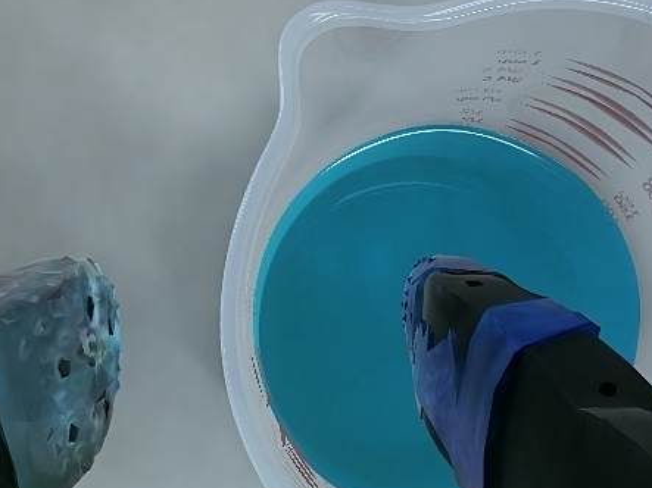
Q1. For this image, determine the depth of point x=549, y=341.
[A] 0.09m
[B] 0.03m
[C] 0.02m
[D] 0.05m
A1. A

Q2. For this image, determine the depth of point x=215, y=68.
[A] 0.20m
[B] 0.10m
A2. A

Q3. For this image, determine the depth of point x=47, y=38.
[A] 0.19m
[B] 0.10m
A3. A

